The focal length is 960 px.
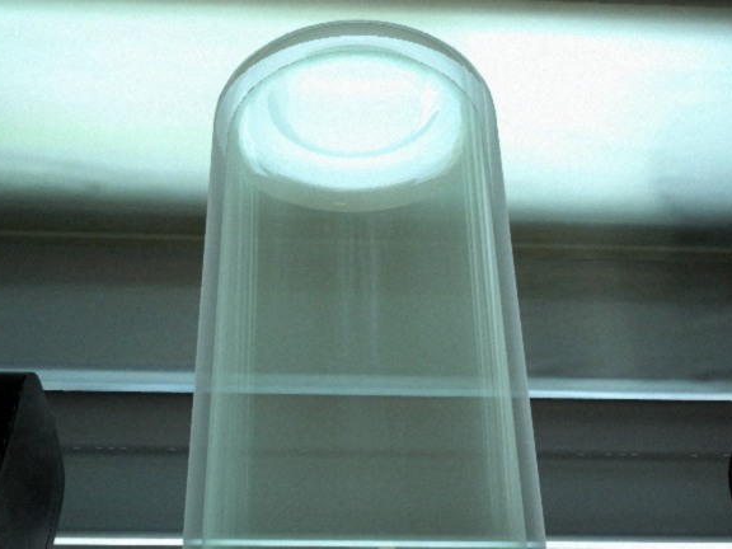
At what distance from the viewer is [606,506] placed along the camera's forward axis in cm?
18.0

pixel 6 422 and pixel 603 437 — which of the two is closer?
pixel 6 422

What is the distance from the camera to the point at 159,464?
177 mm

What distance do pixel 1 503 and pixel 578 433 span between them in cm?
11.9

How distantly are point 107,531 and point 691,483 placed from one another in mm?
109

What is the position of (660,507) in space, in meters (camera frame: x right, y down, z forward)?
(0.055, 0.043, 0.181)

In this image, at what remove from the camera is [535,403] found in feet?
0.62

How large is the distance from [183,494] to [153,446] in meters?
0.01

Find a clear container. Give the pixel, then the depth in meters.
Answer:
(303, 331), 0.106 meters

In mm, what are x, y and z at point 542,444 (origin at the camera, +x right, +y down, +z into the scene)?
(34, 33, 185)

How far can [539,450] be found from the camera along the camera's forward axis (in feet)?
0.61

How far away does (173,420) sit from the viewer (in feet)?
0.59

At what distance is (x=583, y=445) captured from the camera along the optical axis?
186 millimetres

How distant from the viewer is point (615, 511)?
7.08 inches

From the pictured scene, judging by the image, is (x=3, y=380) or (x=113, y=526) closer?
(x=3, y=380)

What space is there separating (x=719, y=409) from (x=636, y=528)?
32 mm

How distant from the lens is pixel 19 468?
0.10m
